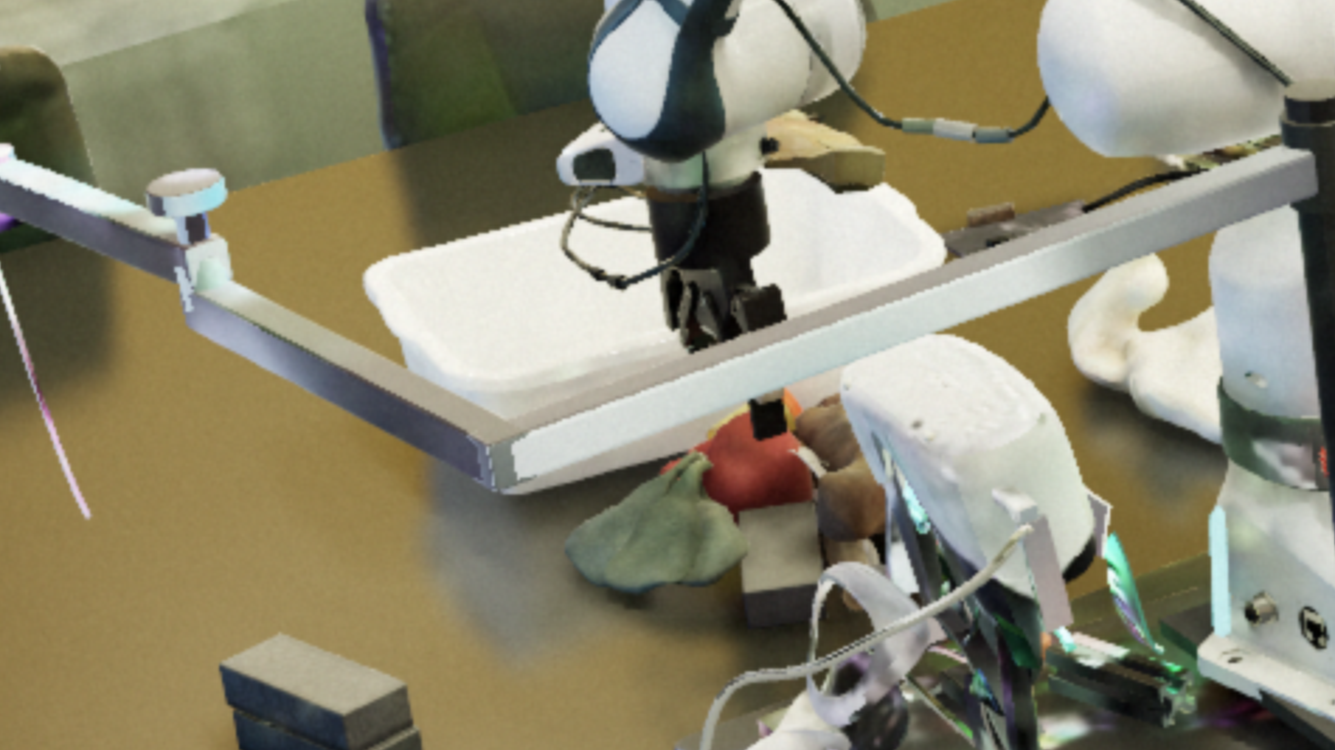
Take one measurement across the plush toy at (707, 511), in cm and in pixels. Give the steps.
Physical size ~ 15.8 cm
Opposite edges: (601, 586), (800, 446)
Apparent size = sqrt((800 - 601)**2 + (586 - 446)**2) = 243 px
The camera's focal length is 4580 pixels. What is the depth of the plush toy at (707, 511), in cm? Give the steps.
Distance = focal length * physical size / apparent size = 4580 * 15.8 / 243 = 297.8 cm
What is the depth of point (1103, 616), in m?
2.533
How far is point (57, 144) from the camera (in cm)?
374.5
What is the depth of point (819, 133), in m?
2.911
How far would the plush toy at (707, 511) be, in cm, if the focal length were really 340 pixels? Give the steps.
Distance = focal length * physical size / apparent size = 340 * 15.8 / 243 = 22.1 cm
